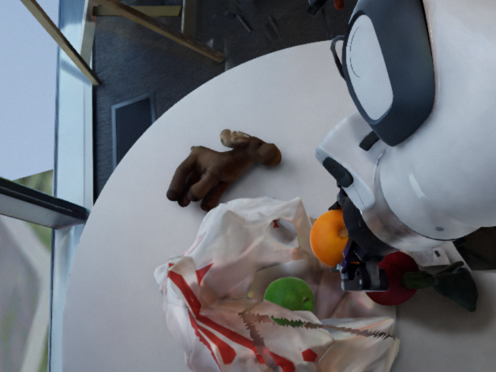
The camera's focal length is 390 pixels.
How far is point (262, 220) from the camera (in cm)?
54.4
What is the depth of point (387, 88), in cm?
23.6
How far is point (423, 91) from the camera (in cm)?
21.9
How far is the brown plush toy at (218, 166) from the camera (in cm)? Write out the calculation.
Physical size ≈ 19.9 cm
Opposite edges: (169, 200), (260, 138)
Size in the image = √((260 − 169)² + (200 − 138)²) = 110 px
Depth = focal length × physical size / size in the image = 390 × 19.9 / 110 = 70.6 cm
